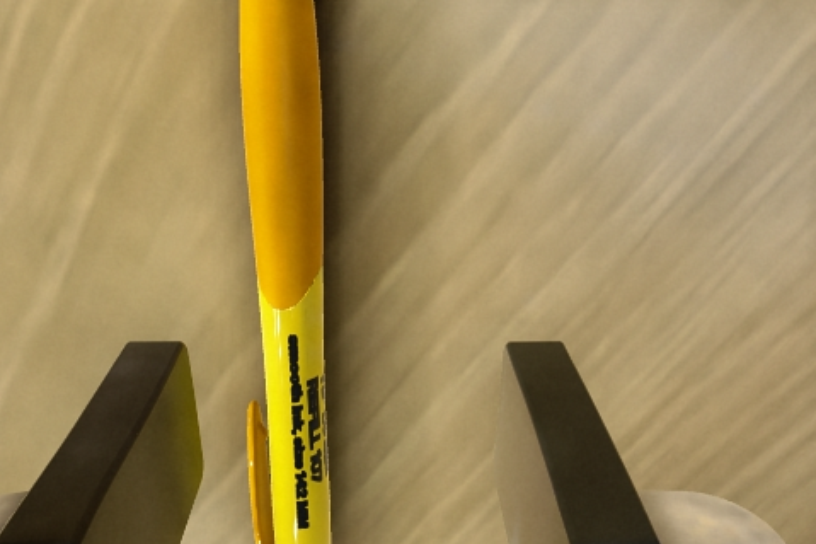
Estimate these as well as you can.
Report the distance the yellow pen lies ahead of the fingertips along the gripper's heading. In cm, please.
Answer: 1.7cm from the fingertips.
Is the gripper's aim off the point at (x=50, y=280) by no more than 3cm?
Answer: No
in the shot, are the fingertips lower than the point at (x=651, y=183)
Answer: Yes.
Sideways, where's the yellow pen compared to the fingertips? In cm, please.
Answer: Estimate: 1.0cm left.
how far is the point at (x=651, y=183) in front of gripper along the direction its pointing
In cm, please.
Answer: 2.8cm ahead.
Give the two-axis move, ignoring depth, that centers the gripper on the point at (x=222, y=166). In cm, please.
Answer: That's 2.0cm left and 2.5cm up.
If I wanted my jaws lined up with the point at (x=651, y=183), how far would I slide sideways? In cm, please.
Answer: It's 4.7cm right.
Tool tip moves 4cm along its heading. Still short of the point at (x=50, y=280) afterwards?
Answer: No
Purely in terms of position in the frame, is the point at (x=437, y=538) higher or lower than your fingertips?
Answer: In the frame, the point at (x=437, y=538) appears lower than the fingertips.
